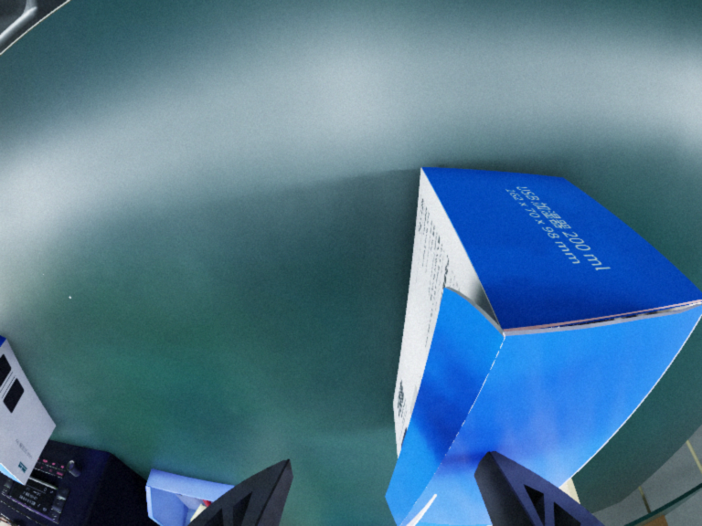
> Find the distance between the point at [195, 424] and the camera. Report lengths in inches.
About 11 inches.
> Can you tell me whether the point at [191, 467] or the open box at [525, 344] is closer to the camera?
The open box at [525, 344].
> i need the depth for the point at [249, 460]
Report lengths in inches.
About 12 inches.
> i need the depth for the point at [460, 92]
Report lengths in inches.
About 5 inches.
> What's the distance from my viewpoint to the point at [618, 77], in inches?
About 5 inches.
